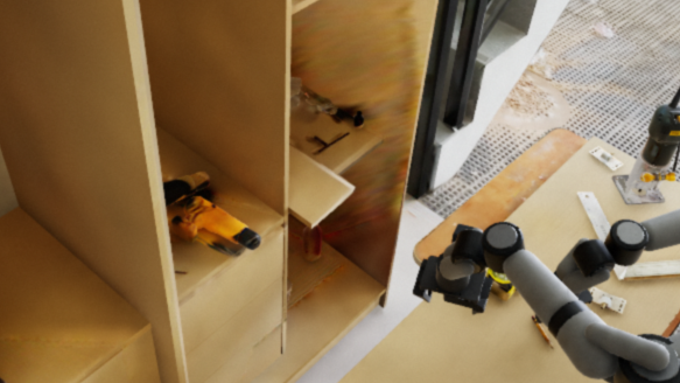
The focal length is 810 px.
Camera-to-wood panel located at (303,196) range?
1.89 meters
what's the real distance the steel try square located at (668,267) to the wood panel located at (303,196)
0.82 meters
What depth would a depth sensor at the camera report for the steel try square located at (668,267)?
1.68 meters
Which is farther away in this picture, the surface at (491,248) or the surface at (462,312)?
the surface at (462,312)
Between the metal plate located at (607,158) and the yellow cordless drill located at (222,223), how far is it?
0.92 meters
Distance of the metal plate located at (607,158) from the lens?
1.91 meters
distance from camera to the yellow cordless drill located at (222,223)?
1.78 meters
